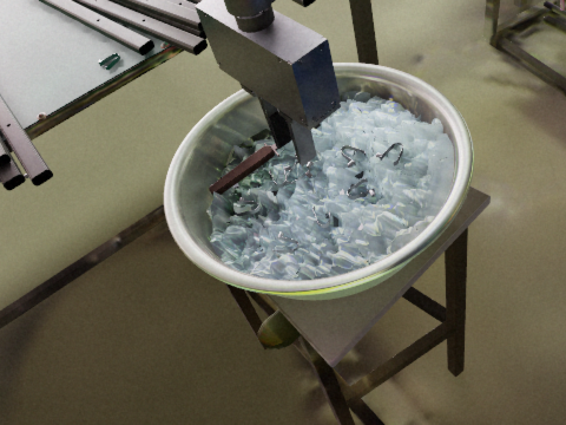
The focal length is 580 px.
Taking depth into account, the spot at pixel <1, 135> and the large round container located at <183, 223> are 36.7 centimeters apart.
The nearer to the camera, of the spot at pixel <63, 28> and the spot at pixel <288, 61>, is the spot at pixel <288, 61>.
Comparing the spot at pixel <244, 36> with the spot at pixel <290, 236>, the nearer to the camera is the spot at pixel <244, 36>.
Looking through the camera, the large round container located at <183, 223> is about 70.7 centimeters away.
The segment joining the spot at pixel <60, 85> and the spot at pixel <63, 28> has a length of 16.9 centimeters.
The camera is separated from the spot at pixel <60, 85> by 92.3 centimeters.
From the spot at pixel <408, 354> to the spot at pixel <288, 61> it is 68.0 centimeters.
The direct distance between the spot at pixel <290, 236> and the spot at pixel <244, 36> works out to 27.4 centimeters.
